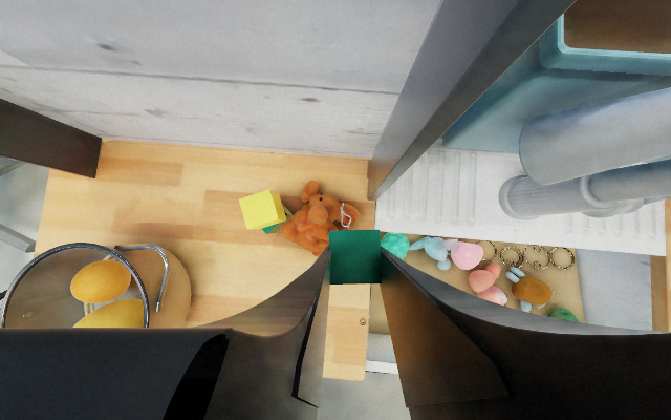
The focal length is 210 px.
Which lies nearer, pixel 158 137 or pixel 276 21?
pixel 276 21

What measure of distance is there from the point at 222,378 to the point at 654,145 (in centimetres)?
14.5

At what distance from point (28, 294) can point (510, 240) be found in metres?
0.481

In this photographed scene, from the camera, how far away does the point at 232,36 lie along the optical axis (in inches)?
4.00

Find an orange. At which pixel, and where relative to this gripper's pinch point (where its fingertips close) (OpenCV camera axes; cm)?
[98,289], offset (-24.1, 5.2, 7.6)

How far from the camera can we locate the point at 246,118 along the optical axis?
0.584 feet

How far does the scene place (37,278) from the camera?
0.630 ft

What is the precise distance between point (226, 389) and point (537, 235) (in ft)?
1.066

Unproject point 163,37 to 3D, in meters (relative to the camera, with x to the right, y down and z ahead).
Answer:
(-0.086, -0.086, 0.105)

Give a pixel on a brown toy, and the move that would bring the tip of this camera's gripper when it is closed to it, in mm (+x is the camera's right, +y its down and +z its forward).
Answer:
(319, 209), offset (-25, -26, 65)

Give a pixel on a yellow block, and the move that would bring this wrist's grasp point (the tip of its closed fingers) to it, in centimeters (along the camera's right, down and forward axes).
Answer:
(265,205), offset (-7.2, -2.9, 5.7)

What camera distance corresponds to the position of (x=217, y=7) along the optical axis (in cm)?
8.9

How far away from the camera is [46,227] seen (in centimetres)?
24.9

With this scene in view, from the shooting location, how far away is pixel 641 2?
10.3cm

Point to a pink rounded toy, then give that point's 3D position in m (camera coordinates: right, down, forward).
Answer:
(464, 259), at (0.183, 0.070, 0.296)

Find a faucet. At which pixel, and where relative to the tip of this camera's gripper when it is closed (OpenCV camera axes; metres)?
(649,130), offset (0.105, -0.054, -0.052)

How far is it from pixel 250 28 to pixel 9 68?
0.597 feet

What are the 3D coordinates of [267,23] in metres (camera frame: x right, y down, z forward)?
(-0.030, -0.083, 0.094)

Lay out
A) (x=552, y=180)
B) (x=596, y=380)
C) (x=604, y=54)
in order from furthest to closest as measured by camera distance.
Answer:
(x=552, y=180) → (x=604, y=54) → (x=596, y=380)

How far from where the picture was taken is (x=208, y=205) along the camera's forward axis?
247 millimetres

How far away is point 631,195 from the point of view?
0.145 meters

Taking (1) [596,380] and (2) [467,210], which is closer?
(1) [596,380]

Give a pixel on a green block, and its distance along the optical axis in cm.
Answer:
(360, 248), 11.6 cm
